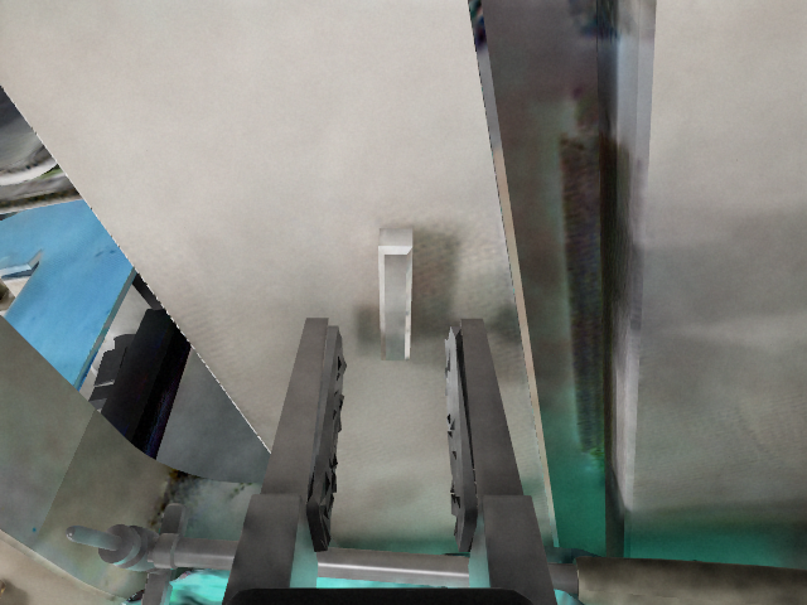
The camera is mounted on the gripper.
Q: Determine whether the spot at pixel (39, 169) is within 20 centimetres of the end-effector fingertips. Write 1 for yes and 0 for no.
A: 1
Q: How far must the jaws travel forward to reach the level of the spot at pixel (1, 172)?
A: 7.1 centimetres
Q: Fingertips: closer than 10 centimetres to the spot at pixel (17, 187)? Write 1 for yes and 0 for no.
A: 0
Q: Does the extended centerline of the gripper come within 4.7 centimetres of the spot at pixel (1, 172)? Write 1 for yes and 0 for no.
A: 0
